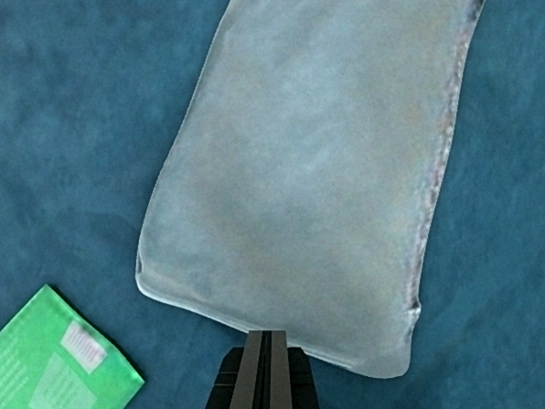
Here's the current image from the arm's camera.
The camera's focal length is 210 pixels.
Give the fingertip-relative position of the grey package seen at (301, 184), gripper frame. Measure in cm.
right 1.8 centimeters, up 6.8 centimeters, forward 5.6 centimeters
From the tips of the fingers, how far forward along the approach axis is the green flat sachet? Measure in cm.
around 7.4 centimeters
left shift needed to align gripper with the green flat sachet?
yes
